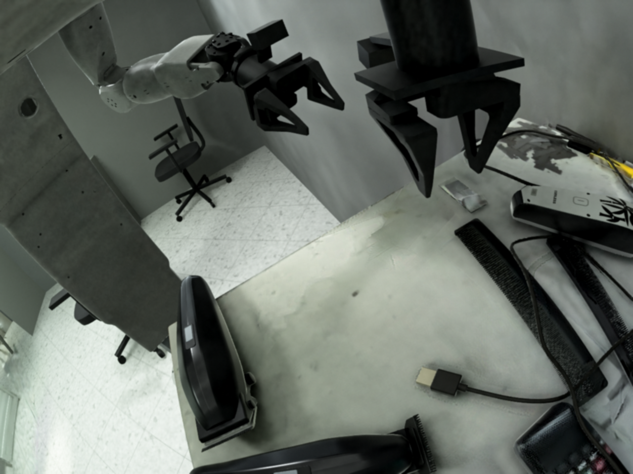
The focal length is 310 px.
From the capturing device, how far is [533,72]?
0.30m

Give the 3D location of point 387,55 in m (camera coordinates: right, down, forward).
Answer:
(0.062, -0.159, 0.234)

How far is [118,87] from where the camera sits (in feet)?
1.83

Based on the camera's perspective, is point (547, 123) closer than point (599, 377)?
No

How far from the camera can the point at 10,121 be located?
9.44 inches

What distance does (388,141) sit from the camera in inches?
31.35

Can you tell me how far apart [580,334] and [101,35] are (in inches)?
34.03

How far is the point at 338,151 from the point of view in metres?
1.22

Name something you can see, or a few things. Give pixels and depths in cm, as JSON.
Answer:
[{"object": "small silver packet", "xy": [458, 187], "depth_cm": 30.5}, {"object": "black long comb", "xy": [515, 283], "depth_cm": 20.5}, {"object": "black clipper", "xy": [205, 348], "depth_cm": 21.2}, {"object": "black-and-white trimmer", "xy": [565, 207], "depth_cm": 19.9}]

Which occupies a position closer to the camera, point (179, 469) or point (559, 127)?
point (559, 127)

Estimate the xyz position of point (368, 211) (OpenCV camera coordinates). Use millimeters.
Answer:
(56, -28, 329)

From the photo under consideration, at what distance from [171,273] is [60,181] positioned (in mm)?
276

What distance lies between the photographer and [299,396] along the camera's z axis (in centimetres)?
20.8

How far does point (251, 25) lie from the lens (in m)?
1.23

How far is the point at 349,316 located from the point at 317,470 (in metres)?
0.13

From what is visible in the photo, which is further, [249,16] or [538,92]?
[249,16]

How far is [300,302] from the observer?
0.893 feet

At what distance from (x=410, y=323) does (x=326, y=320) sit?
70mm
